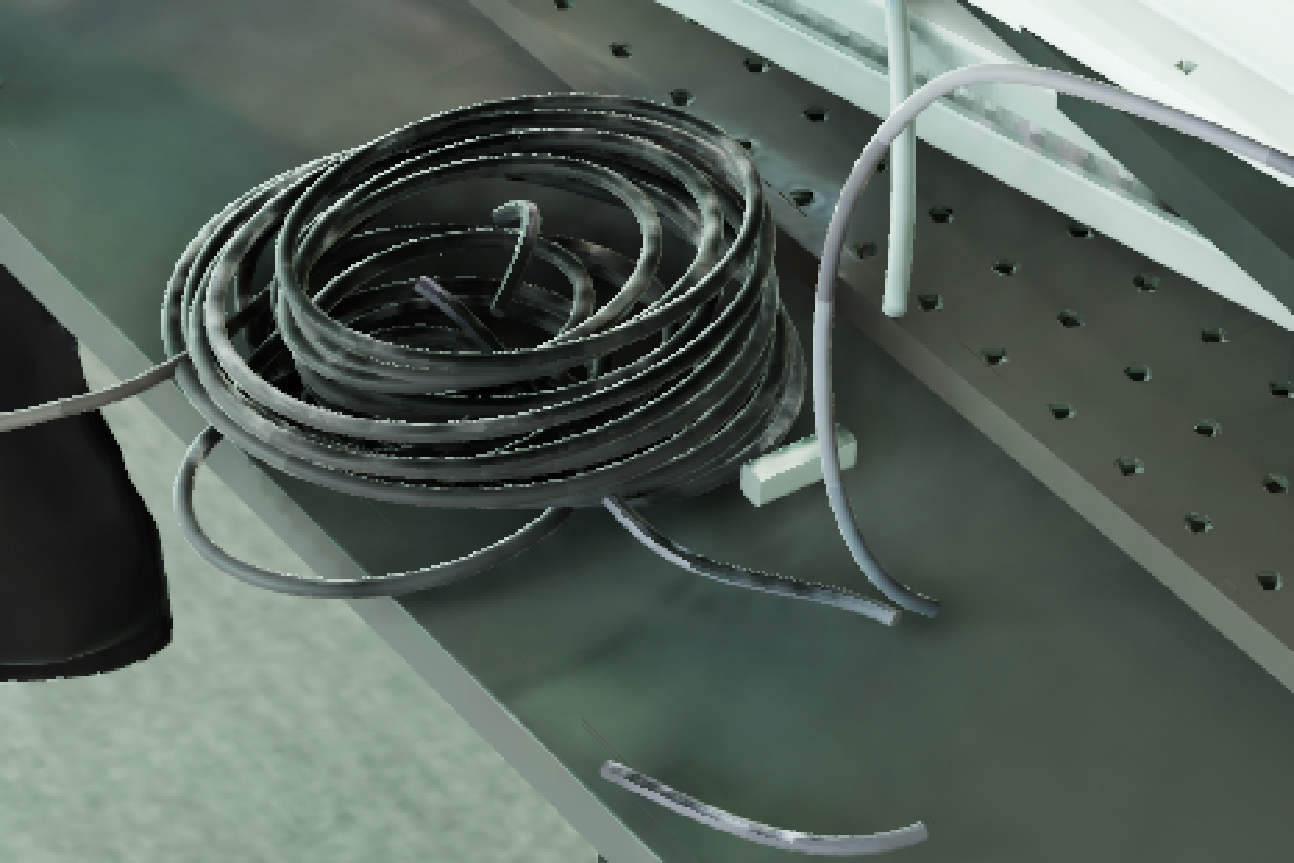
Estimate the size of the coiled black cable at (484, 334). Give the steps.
Real size ≈ 15.3 cm
Edge pixels: (198, 436), (776, 230)
Apparent size = √((776 − 198)² + (436 − 230)²) = 614 px
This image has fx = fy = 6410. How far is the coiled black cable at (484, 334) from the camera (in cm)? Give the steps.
Depth = focal length × real size ÷ apparent size = 6410 × 15.3 ÷ 614 = 159.7 cm
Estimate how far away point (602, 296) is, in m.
1.640
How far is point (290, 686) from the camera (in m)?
2.587
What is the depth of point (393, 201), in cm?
161.3
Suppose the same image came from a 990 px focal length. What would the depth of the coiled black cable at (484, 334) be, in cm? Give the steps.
Depth = focal length × real size ÷ apparent size = 990 × 15.3 ÷ 614 = 24.7 cm
